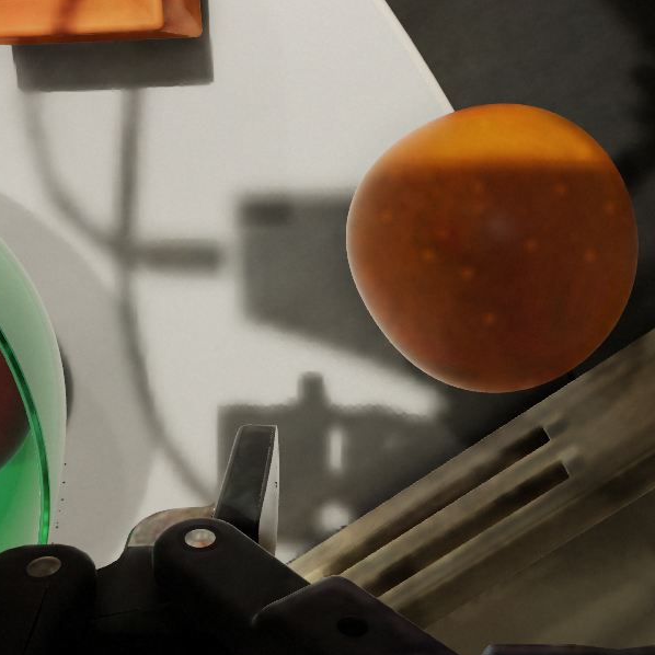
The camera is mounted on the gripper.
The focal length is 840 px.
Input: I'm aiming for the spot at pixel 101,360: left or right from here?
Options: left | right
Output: left
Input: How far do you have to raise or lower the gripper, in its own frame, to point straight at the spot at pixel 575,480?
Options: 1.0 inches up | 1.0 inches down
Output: 1.0 inches down
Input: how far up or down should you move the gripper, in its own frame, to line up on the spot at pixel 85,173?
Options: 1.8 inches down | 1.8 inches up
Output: 1.8 inches up
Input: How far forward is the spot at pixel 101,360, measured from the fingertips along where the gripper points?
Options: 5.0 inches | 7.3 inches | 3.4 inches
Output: 3.4 inches
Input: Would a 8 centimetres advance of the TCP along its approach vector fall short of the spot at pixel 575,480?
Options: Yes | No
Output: No
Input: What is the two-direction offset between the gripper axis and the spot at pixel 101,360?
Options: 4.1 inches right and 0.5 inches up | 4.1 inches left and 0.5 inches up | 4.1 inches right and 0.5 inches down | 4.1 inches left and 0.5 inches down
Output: 4.1 inches left and 0.5 inches down
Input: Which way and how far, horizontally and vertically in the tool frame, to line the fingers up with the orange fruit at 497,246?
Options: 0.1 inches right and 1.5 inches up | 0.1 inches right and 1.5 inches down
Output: 0.1 inches right and 1.5 inches up
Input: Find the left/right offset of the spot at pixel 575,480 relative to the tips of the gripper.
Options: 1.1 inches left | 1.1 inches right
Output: 1.1 inches right
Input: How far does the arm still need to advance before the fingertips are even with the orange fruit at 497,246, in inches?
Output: 0.5 inches
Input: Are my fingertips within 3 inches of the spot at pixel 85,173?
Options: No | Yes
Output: No
